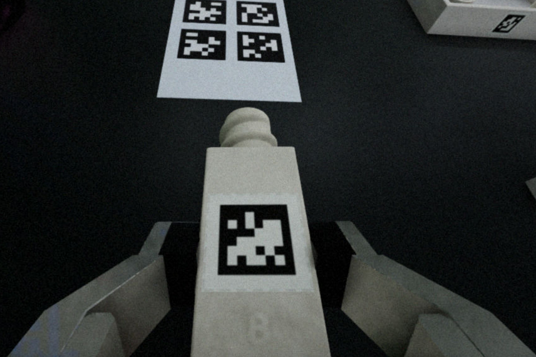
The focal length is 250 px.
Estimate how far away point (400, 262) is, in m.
0.166
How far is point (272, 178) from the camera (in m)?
0.078
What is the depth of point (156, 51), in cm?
25.3
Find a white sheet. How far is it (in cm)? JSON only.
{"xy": [215, 54], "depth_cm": 25.5}
